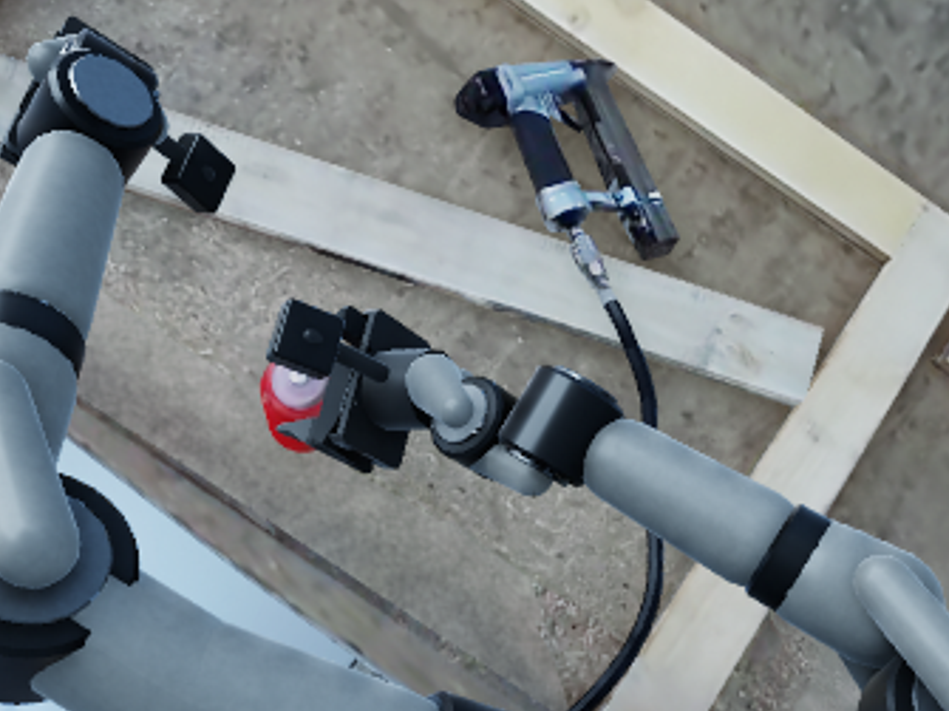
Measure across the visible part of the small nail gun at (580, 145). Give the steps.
Actual size: about 22.1 cm
Endpoints: (519, 65), (663, 254)
Apparent size = sqrt((663 - 519)^2 + (254 - 65)^2) = 238 px
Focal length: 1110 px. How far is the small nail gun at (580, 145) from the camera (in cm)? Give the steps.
Distance = focal length * actual size / apparent size = 1110 * 22.1 / 238 = 103.1 cm
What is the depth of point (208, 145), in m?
0.788
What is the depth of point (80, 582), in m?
0.461
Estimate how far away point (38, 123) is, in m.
0.598
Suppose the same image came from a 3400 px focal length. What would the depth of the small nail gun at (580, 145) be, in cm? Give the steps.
Distance = focal length * actual size / apparent size = 3400 * 22.1 / 238 = 315.7 cm
